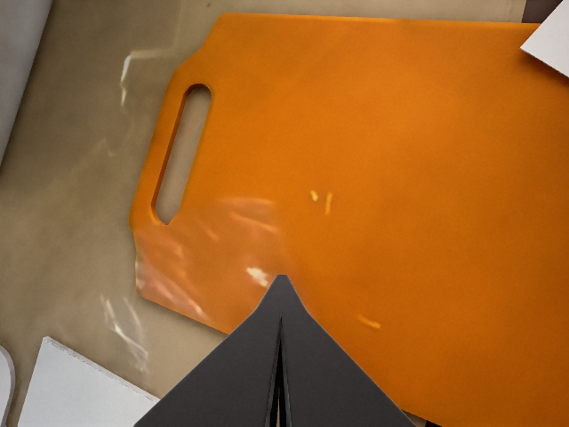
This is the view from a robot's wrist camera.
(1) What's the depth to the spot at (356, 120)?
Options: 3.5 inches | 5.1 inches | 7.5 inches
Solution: 5.1 inches
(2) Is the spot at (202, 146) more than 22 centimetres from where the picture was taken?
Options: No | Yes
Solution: No
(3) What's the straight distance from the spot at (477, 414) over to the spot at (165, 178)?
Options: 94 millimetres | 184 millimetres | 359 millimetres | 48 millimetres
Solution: 184 millimetres
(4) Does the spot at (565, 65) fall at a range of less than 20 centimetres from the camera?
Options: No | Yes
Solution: Yes
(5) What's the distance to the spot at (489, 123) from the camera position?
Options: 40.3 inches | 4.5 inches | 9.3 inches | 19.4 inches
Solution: 4.5 inches
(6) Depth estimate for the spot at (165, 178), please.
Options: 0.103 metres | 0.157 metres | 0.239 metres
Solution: 0.157 metres
